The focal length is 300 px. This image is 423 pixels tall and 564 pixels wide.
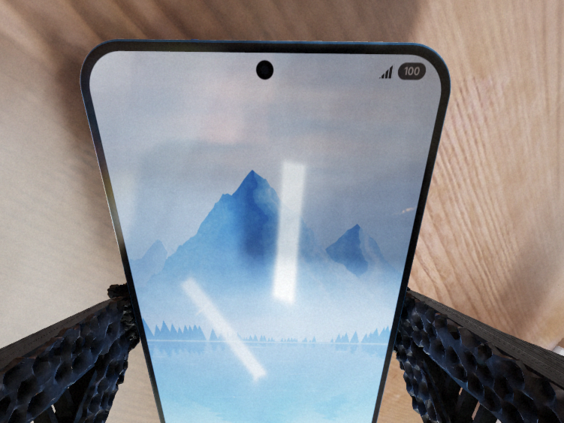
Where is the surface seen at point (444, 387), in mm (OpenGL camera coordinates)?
(39, -42, -71)

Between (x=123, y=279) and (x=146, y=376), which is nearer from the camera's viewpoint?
(x=123, y=279)

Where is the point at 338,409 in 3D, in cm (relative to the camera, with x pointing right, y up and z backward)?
(1.9, -6.5, -9.9)

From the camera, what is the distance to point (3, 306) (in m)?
0.107

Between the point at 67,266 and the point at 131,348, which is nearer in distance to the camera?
the point at 131,348

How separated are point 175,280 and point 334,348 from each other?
0.050 meters

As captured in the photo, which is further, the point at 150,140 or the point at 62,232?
the point at 62,232

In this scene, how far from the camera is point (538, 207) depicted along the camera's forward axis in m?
0.270

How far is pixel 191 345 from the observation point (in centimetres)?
8.8

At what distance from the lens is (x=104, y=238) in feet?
0.372

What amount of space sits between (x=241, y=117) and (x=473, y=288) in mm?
296

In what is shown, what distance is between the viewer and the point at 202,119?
0.062 m

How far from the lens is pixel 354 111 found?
6.1 centimetres

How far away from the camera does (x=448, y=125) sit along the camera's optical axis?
0.571ft

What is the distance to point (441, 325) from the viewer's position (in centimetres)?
6.7

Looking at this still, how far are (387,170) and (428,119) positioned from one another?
1.3 cm

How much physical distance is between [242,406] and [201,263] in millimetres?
57
